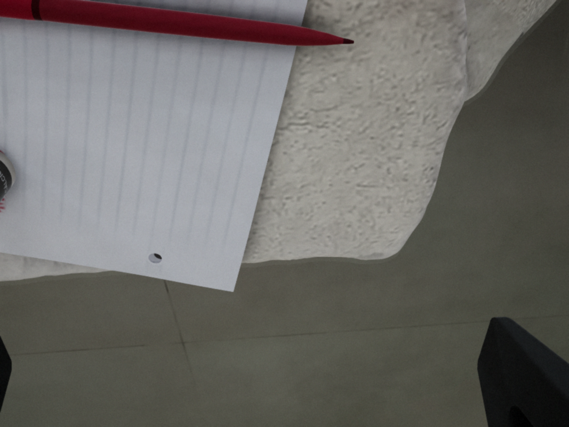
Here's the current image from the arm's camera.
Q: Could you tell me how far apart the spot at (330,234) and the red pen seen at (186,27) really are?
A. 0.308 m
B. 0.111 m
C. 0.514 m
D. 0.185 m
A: B
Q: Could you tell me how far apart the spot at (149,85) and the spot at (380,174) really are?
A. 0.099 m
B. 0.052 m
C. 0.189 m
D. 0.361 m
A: A
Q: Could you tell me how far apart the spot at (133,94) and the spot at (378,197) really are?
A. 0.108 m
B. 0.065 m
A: A
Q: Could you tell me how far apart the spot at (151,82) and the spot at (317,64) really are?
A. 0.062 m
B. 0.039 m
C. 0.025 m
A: A
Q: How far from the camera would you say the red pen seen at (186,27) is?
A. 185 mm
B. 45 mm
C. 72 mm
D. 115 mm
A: A
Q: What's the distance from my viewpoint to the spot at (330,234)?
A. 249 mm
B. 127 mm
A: A
